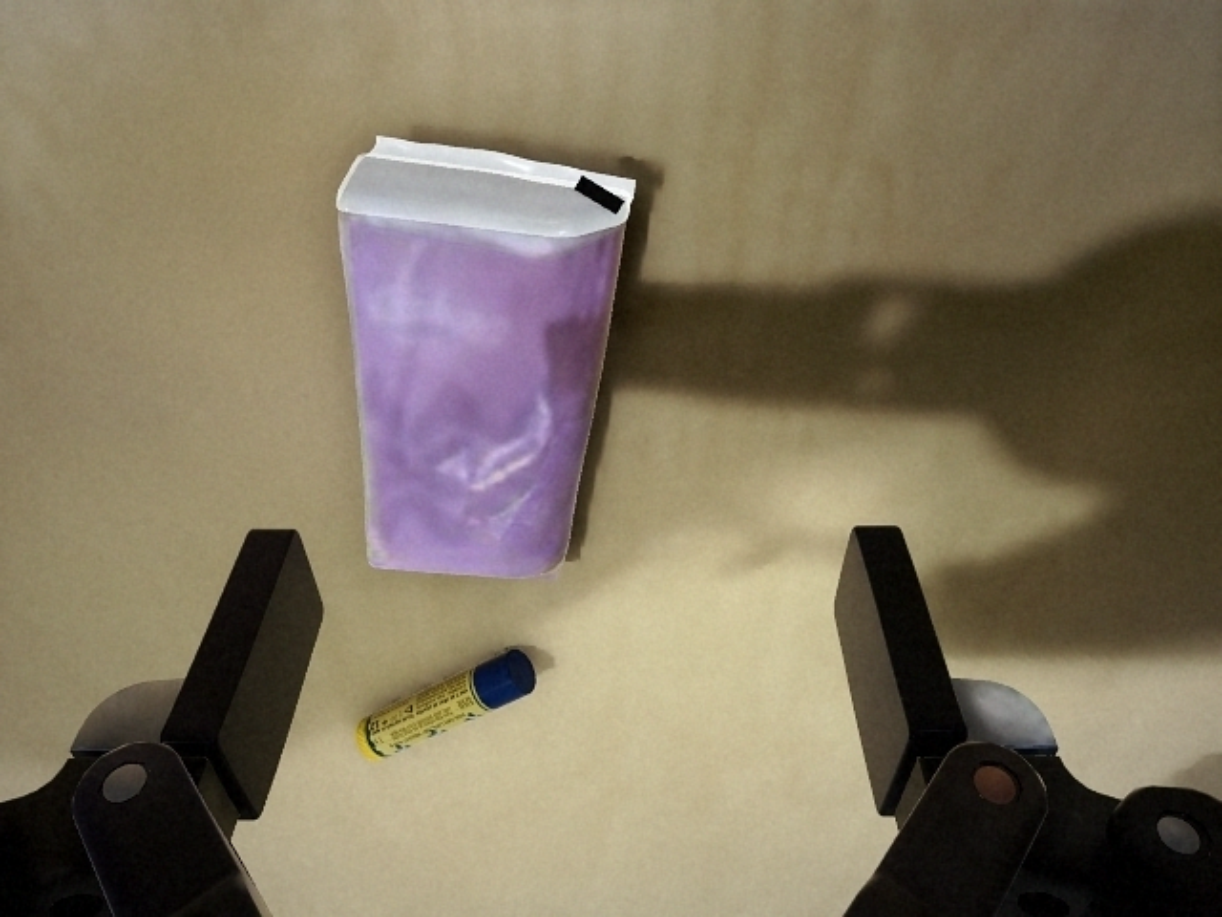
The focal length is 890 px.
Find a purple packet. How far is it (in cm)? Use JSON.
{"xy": [480, 436], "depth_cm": 21.3}
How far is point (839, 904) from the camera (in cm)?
42.2
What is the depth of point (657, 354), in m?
0.221
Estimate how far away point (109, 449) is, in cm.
24.0
